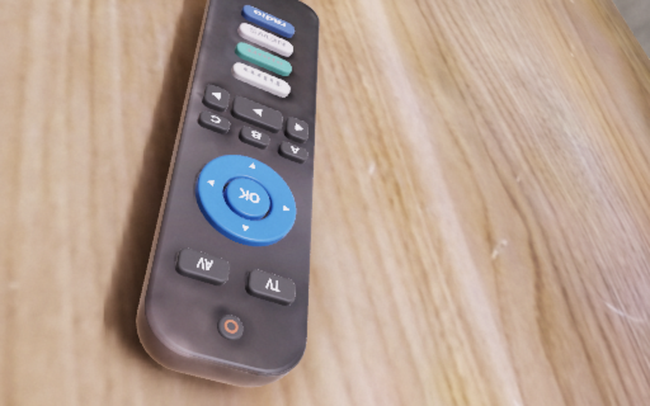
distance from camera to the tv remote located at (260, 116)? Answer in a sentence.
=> That's 19.1 centimetres.
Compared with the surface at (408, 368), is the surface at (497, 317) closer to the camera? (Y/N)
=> N
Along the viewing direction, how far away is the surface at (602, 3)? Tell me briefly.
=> Depth: 44.4 centimetres.
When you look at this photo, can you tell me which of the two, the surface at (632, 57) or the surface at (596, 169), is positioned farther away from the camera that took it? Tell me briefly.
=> The surface at (632, 57), by depth.
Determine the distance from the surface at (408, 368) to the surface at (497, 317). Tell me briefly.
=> Straight line: 4.5 centimetres.
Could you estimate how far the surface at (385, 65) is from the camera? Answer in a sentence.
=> It's 27.7 centimetres away.
